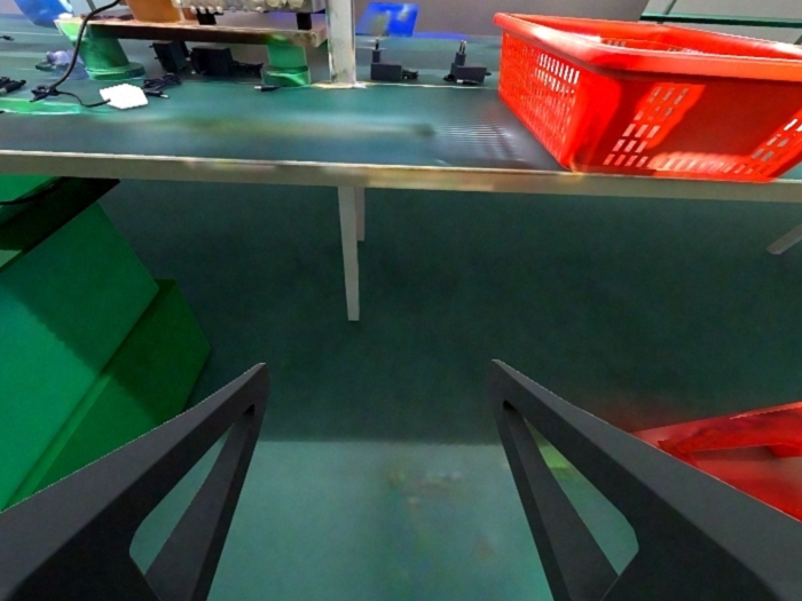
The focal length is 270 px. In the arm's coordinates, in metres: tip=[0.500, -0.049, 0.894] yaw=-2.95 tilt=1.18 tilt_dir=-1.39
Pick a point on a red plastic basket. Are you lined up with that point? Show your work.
Red plastic basket: at (783, 85)
Going straight down, the gripper lands at: (367, 504)
Gap right in the picture ≈ 0.325 m
Gap up in the picture ≈ 0.209 m
Picture right, in the arm's axes = (cos(yaw), sin(yaw)) = (cos(-2.95), sin(-2.95)) = (-0.982, -0.190)
Picture up, in the arm's axes = (-sin(yaw), cos(yaw)) = (0.190, -0.982)
Move = gap right × picture right + gap up × picture up = 0.325 × (-0.982, -0.190) + 0.209 × (0.190, -0.982) = (-0.279, -0.267) m
New position = tip + move = (0.500, -0.049) + (-0.279, -0.267) = (0.221, -0.316) m
Distance to move = √((-0.279)² + (-0.267)²) = 0.386 m
Lined up (within 0.02 m)? 0.386 ≥ 0.02, so no
